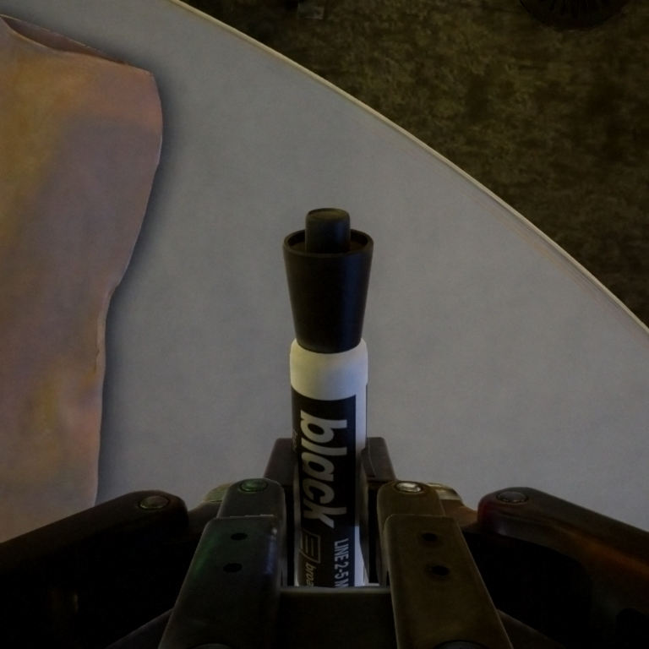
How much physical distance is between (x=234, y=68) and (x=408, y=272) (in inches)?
3.76

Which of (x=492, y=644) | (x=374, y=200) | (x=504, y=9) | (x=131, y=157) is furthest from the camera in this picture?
(x=504, y=9)

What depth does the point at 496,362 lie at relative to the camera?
0.240 m

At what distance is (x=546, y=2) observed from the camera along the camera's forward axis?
89.2 cm

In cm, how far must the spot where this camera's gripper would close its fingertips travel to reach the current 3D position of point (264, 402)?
7.8

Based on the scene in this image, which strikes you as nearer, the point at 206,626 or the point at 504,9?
the point at 206,626

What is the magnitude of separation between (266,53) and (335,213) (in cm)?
11.2

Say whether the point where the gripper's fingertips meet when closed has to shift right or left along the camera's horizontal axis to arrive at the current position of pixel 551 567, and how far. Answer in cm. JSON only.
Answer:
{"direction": "right", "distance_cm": 4.0}

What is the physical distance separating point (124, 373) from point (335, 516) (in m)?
0.114

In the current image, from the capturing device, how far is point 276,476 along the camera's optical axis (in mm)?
129

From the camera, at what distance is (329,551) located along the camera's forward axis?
0.500 ft

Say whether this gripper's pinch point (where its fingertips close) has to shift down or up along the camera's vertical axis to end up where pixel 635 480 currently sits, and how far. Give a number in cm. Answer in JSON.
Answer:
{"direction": "down", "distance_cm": 2.6}

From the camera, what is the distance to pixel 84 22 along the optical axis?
0.202 meters

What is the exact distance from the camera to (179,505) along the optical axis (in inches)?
4.31

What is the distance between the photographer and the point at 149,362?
0.744ft

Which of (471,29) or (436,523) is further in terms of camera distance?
(471,29)

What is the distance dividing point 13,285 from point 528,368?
0.629 ft

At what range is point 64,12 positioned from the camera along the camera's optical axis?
0.201 m

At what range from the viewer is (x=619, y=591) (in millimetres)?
88

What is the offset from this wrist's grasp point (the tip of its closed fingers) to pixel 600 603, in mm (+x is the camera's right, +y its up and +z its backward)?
(40, -2, 70)

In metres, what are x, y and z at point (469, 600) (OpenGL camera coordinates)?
(0.017, -0.032, -0.069)

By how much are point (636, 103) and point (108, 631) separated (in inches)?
41.68

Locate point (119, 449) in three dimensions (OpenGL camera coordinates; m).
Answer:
(-0.079, -0.048, -0.232)

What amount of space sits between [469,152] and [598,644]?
0.910 metres

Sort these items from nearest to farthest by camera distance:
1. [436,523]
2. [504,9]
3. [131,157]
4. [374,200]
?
[436,523] → [131,157] → [374,200] → [504,9]

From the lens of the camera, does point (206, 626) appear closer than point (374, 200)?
Yes

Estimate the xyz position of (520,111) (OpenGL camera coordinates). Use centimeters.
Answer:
(29.9, 32.6, -92.2)
